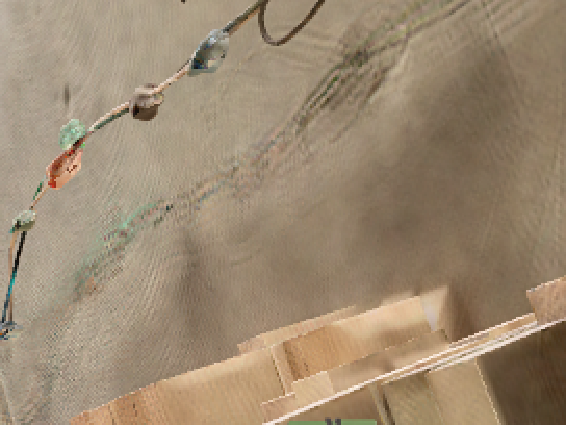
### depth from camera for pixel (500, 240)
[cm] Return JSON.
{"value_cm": 57.2}

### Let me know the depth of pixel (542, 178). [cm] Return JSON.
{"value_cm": 54.4}

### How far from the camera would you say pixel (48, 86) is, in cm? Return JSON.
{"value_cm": 96.2}

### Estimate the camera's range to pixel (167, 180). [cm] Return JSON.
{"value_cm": 82.9}

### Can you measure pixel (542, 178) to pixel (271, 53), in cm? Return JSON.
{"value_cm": 24.9}

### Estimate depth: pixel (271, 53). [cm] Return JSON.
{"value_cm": 70.5}

